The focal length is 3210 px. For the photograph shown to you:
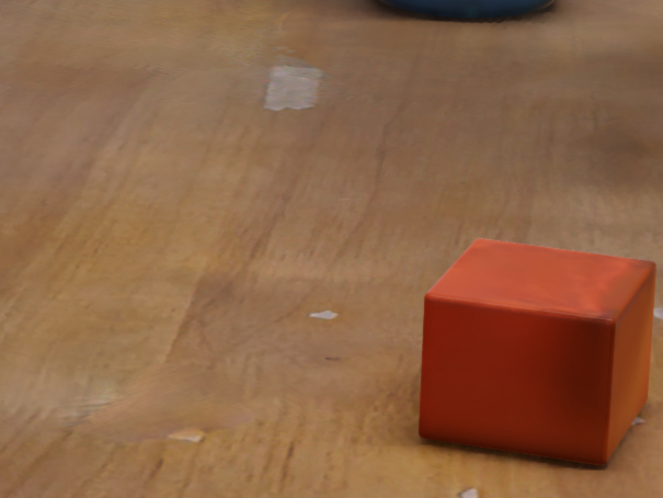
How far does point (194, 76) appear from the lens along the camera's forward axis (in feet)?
2.77

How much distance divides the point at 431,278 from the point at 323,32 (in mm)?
205

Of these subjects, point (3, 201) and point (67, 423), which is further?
point (3, 201)

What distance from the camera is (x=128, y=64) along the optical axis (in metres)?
0.85

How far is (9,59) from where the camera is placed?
85.3 cm

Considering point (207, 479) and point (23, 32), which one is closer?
point (207, 479)

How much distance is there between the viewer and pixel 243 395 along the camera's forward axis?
2.059ft

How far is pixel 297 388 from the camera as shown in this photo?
631 mm

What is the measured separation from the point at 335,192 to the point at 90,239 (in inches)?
2.64

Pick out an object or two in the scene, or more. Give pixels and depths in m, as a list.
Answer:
- red box (547, 328): 0.592 m

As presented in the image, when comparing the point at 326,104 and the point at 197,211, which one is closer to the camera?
the point at 197,211

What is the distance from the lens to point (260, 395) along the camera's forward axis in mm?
628

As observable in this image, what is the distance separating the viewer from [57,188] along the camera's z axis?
0.75 m

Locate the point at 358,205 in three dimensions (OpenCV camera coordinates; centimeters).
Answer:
(0.6, -1.0, 74.3)

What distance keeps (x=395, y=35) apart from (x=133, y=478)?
1.054 feet

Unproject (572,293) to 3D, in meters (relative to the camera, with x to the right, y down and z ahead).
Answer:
(0.045, 0.008, 0.600)

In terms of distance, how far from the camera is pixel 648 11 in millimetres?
920
